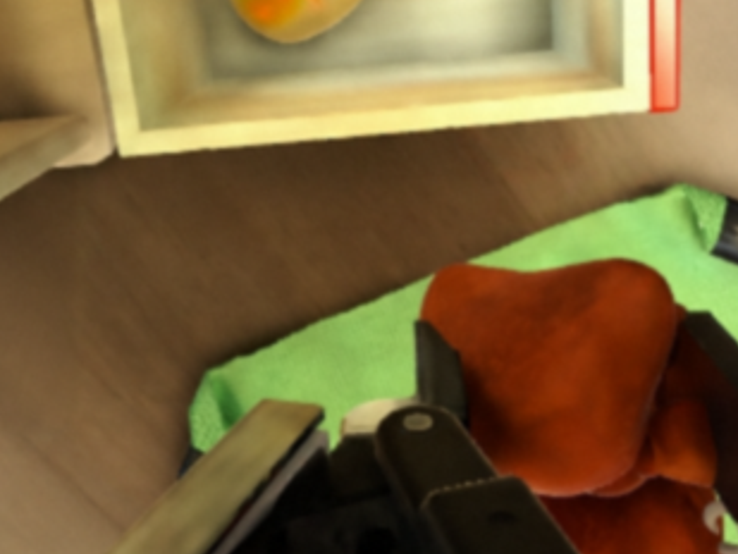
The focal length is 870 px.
As for the point at (x=617, y=17) and the point at (x=290, y=392), the farther away is the point at (x=290, y=392).
The estimated depth of the point at (x=593, y=516) from the camera is 15.5 centimetres.
The estimated depth of the point at (x=294, y=526) from the camera is 11.3 centimetres.
Along the camera's viewing axis, the point at (x=495, y=251) is 28.5 centimetres out.
Relative to the camera, the point at (x=646, y=347) sits at a depth of 13.4 centimetres.
The Euclidean distance from the point at (x=185, y=185) to the point at (x=593, y=516) measures 17.6 centimetres.
